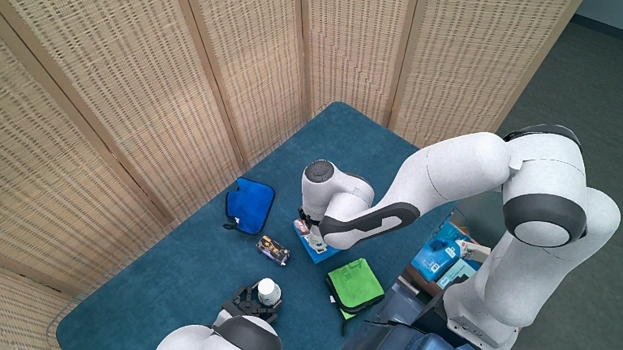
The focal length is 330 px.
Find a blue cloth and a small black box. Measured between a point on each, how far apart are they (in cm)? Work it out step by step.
Blue cloth: pixel (251, 199), depth ≈ 124.8 cm
Small black box: pixel (277, 254), depth ≈ 111.9 cm
Offset across the image ≈ 21.0 cm
Depth offset = 124.8 − 111.9 = 12.9 cm
Straight-line distance = √(offset across the image² + depth offset²) = √(21.0² + 12.9²) = 24.6 cm
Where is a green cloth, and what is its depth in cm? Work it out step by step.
Pixel: (346, 283)
Opposite edges: (339, 268), (362, 313)
Size in the image = √((362 − 339)² + (313 − 268)²) = 51 px
Real size ≈ 15.3 cm
Distance from the camera = focal length × real size ÷ size in the image = 330 × 15.3 ÷ 51 = 99.0 cm
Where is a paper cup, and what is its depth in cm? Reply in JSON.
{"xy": [272, 294], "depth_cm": 100.8}
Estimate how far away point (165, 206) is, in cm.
159.6
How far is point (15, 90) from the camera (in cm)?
90.3
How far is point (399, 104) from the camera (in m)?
1.788
